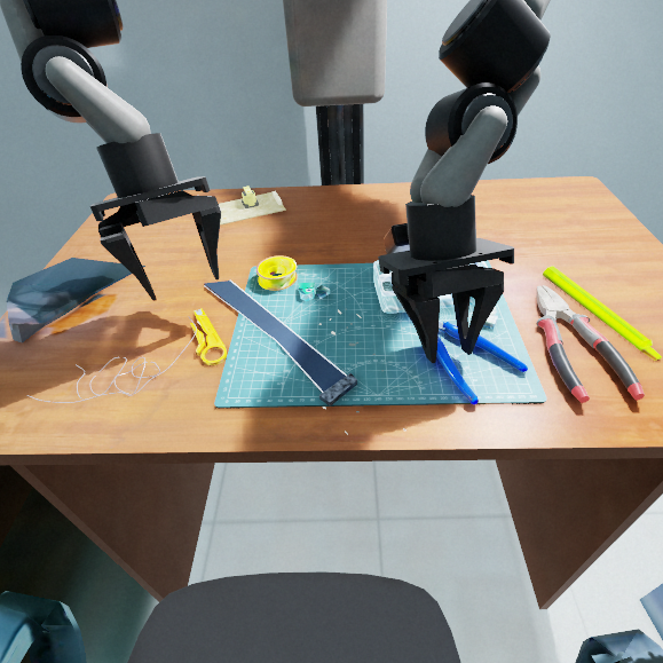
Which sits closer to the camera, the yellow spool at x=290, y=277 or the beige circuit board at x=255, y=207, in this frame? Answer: the yellow spool
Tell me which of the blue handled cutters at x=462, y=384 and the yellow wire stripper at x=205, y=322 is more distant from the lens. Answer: the yellow wire stripper
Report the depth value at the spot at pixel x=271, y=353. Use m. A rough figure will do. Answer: 0.45 meters
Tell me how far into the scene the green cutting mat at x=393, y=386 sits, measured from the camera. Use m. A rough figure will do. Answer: 0.41 meters
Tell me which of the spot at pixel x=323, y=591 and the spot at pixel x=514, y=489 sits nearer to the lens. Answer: the spot at pixel x=323, y=591
